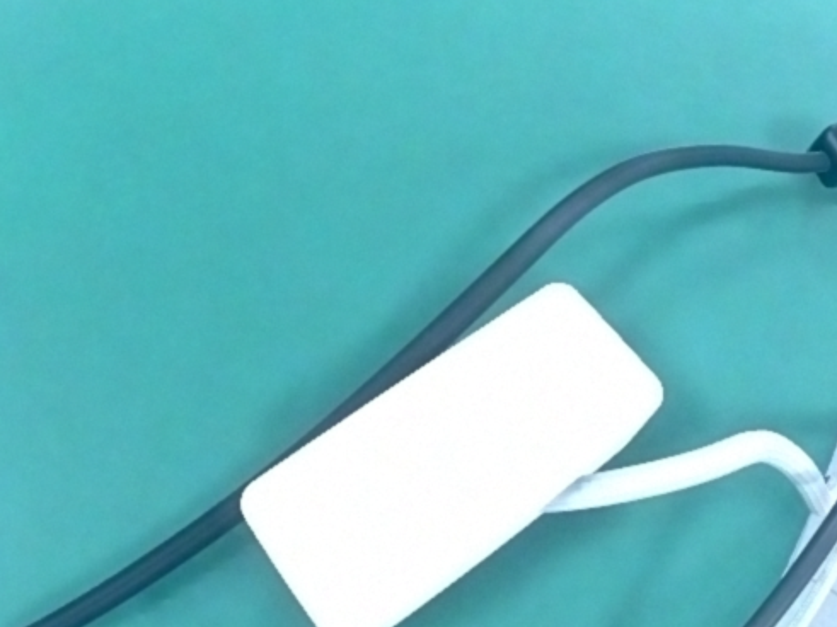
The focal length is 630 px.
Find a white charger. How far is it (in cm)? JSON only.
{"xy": [420, 518], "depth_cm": 7.3}
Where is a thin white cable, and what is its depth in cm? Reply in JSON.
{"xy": [800, 626], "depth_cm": 8.3}
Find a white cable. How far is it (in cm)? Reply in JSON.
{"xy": [786, 455], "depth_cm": 8.5}
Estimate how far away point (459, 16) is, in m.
0.146
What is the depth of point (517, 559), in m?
0.091
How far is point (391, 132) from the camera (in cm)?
12.6
